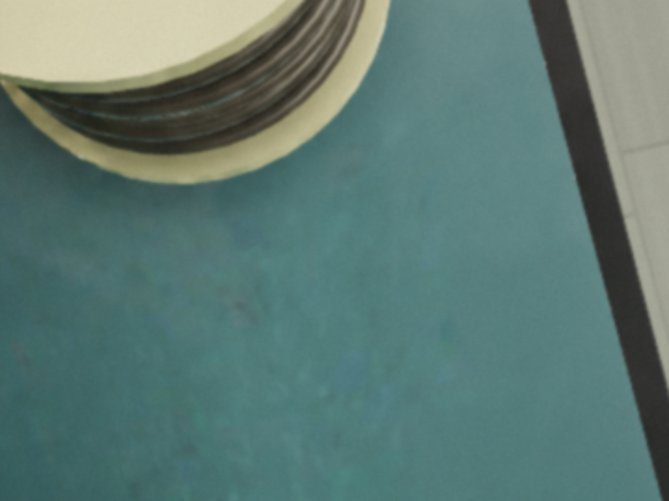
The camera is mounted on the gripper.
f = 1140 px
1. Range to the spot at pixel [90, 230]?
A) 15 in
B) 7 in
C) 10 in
C
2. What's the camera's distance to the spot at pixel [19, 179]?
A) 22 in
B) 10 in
B
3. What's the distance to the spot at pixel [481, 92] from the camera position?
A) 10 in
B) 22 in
A
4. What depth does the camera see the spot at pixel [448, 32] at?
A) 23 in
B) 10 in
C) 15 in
B
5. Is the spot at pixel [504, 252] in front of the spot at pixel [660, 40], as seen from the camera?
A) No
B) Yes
B
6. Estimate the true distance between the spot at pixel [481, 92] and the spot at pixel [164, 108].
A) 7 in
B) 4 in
B
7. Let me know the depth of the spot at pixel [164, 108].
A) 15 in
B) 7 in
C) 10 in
B
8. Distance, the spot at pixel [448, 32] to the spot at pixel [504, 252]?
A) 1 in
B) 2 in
B
